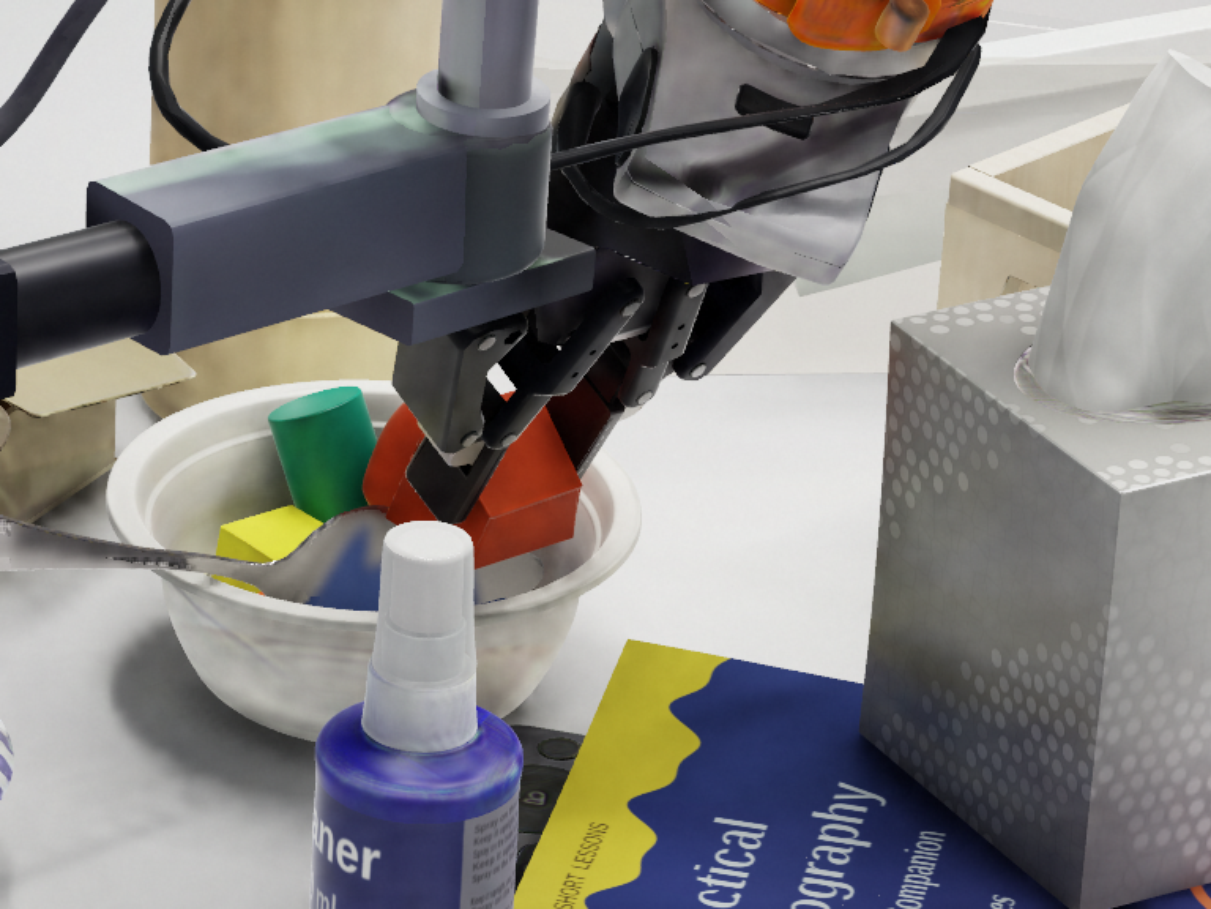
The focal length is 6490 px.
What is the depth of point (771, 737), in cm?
181.6
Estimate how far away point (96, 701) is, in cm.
189.7
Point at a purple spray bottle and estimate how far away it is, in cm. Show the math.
Pixel: (451, 811)
Opposite edges: (315, 781), (520, 790)
Size in the image = sqrt((520 - 315)**2 + (790 - 781)**2) = 205 px
True size ~ 5.0 cm
Depth = focal length * true size / size in the image = 6490 * 5.0 / 205 = 158.3 cm
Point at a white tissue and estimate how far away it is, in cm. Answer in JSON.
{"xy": [1172, 313], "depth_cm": 172.8}
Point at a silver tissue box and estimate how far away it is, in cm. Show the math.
Pixel: (1099, 693)
Opposite edges: (1136, 901), (1175, 401)
Size in the image = sqrt((1175 - 1136)**2 + (901 - 401)**2) = 502 px
True size ~ 13.6 cm
Depth = focal length * true size / size in the image = 6490 * 13.6 / 502 = 175.8 cm
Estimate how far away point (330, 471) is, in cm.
192.6
